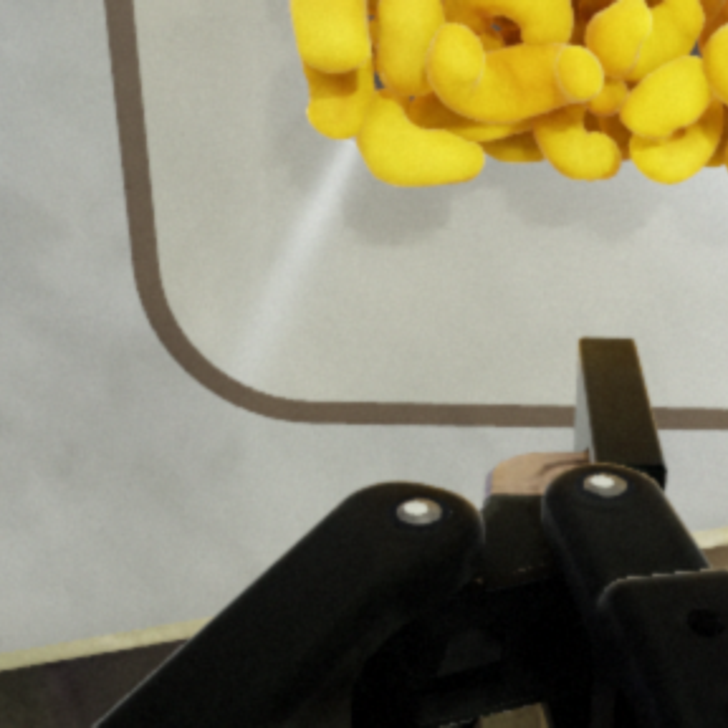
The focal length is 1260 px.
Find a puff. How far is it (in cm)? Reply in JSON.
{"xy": [570, 74], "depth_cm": 27.6}
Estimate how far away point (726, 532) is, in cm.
38.8
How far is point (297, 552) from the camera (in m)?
0.112
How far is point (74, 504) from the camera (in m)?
0.380
